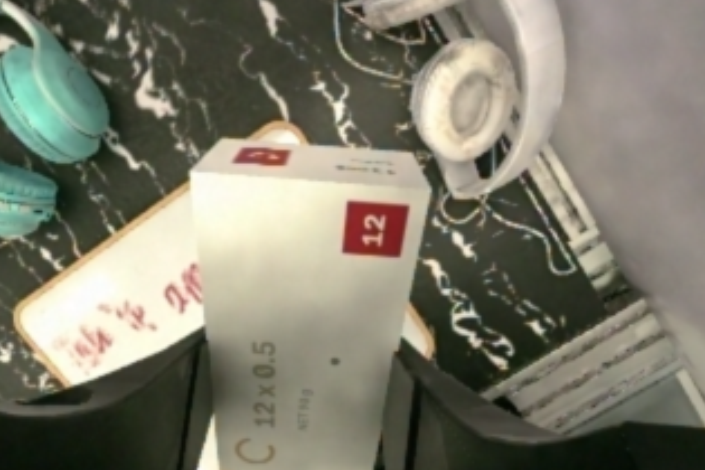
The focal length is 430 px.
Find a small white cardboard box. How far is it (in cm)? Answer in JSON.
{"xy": [267, 207], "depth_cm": 10.2}
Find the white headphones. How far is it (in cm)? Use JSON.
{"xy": [468, 106], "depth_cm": 34.0}
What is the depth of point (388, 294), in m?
0.114
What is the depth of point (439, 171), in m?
0.398
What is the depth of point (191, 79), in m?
0.384
